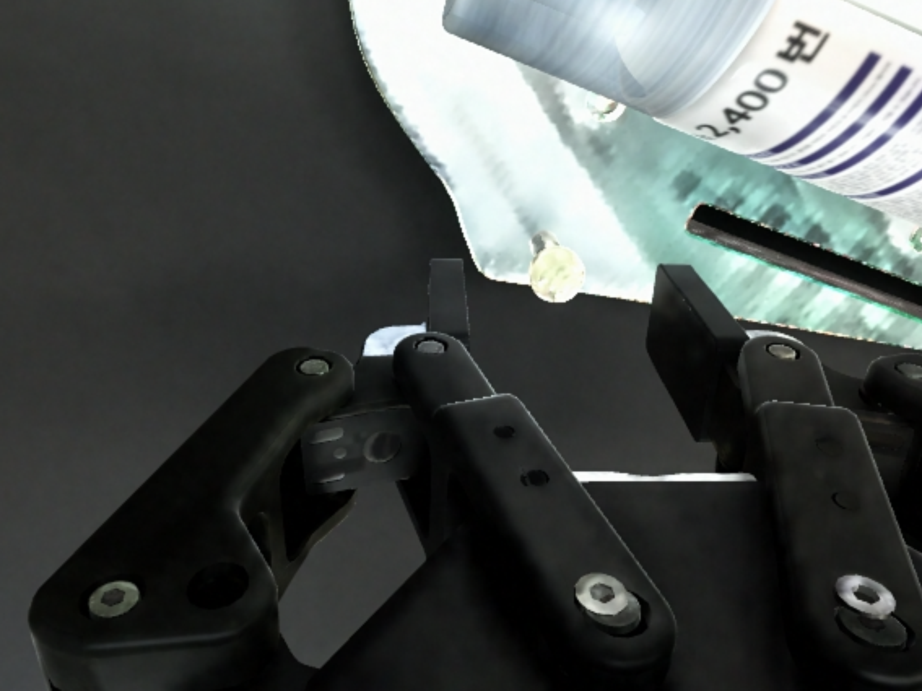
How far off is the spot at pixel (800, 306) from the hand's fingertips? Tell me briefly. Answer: Estimated at 9.6 centimetres.
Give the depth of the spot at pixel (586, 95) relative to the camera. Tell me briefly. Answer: Looks like 19.7 centimetres.
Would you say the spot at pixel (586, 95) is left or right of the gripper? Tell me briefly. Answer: Confirmed: right.
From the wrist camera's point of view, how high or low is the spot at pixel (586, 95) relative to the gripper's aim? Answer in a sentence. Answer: I'd say 3.5 centimetres up.
